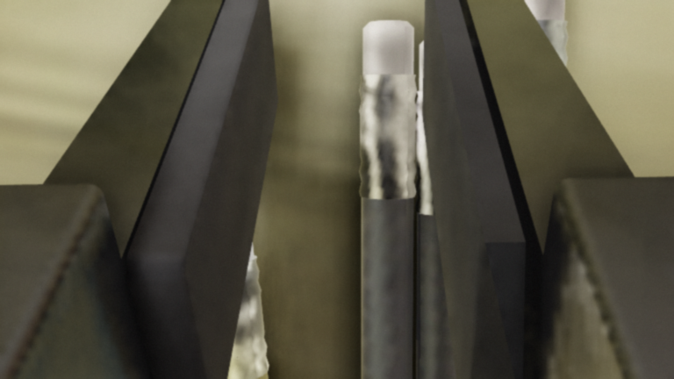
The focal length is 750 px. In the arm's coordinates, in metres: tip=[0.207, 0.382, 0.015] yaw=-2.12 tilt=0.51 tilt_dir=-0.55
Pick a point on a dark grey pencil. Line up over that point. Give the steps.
Dark grey pencil: at (377, 88)
Going straight down, the gripper lands at: (352, 54)
Error right in the image: about 0.003 m
Error up in the image: about -0.005 m
Image right, in the arm's axes = (cos(yaw), sin(yaw)) = (cos(-2.12), sin(-2.12)) = (-0.522, -0.853)
Image up, in the arm's axes = (-sin(yaw), cos(yaw)) = (0.853, -0.522)
Move = error right * image right + error up * image up = 0.003 * (-0.522, -0.853) + (-0.005) * (0.853, -0.522) = (-0.006, 0.000) m
Goal = tip + move = (0.207, 0.382) + (-0.006, 0.000) = (0.201, 0.382) m
Distance to move = sqrt((-0.006)^2 + 0.000^2) = 0.006 m
Lined up before the move (within 0.02 m)? 0.006 < 0.02, so yes
